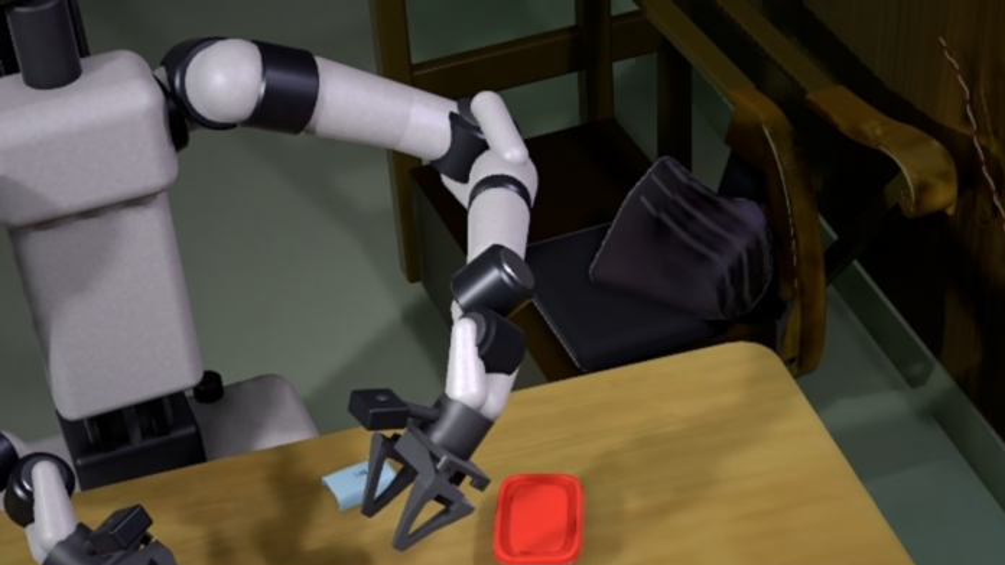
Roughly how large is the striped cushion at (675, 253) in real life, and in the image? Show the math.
Real span ≈ 31.8 cm
Opposite edges: (554, 333), (754, 202)
Apparent span = √((754 − 554)² + (333 − 202)²) = 239 px
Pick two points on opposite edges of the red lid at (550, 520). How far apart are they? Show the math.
Real span ≈ 8.7 cm
Opposite edges: (495, 520), (583, 520)
Apparent span = 583 − 495 = 88 px
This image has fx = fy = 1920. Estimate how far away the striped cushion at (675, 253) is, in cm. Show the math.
Depth = focal length × real span ÷ apparent span = 1920 × 31.8 ÷ 239 = 255.5 cm
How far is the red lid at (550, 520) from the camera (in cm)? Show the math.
Depth = focal length × real span ÷ apparent span = 1920 × 8.7 ÷ 88 = 189.8 cm
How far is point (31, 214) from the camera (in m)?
1.949
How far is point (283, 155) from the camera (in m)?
3.367
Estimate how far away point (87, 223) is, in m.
2.015
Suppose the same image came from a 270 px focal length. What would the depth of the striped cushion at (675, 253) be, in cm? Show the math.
Depth = focal length × real span ÷ apparent span = 270 × 31.8 ÷ 239 = 35.9 cm
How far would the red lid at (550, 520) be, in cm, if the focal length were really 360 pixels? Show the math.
Depth = focal length × real span ÷ apparent span = 360 × 8.7 ÷ 88 = 35.6 cm
